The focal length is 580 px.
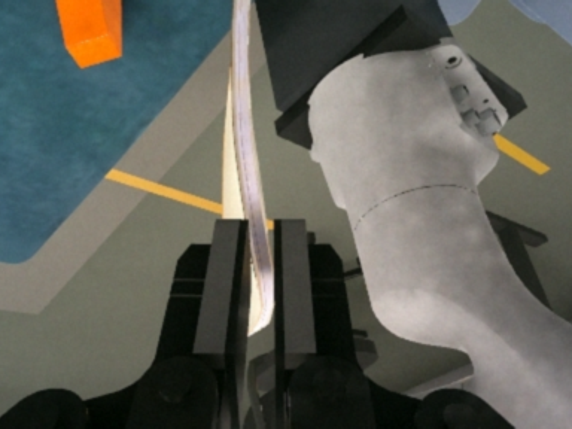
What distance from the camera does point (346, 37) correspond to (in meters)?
0.52

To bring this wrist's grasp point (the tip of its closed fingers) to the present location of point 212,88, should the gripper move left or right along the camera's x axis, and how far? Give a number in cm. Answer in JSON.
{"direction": "left", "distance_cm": 20.0}

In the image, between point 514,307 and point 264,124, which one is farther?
point 264,124

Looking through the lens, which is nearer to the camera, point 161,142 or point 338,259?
point 338,259

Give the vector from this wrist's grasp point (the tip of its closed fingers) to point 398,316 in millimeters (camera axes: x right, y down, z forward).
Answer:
(89, 64, 313)

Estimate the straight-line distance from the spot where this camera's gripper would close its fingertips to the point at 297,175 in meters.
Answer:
1.91

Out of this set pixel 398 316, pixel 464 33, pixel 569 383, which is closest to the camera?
pixel 569 383

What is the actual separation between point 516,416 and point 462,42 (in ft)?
4.74

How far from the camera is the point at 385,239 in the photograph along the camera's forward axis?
0.45 m

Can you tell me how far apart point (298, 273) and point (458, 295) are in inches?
12.64

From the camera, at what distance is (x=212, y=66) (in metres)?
1.55

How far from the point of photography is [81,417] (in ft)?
0.27

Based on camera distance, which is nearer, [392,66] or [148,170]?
[392,66]

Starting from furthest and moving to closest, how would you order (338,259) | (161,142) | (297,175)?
(297,175) → (161,142) → (338,259)

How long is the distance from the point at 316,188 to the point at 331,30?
1.57m

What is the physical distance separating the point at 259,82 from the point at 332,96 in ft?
3.73

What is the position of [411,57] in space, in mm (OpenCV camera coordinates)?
(110, -138, 511)

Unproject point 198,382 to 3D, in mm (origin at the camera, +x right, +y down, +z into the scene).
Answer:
(-13, 25, 87)

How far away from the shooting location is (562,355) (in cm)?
36.3

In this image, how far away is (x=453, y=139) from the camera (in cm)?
48.5

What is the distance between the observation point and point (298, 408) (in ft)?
0.27

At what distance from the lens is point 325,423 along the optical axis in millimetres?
82

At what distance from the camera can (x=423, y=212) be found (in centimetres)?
44.2

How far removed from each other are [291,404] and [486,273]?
35.8 cm

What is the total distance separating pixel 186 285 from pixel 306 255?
0.92 inches

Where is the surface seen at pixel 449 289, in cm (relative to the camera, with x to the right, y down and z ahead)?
(11.4, 5.3, 40.7)

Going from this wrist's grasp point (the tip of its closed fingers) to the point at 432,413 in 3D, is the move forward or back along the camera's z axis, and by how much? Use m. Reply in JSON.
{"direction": "back", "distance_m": 0.040}
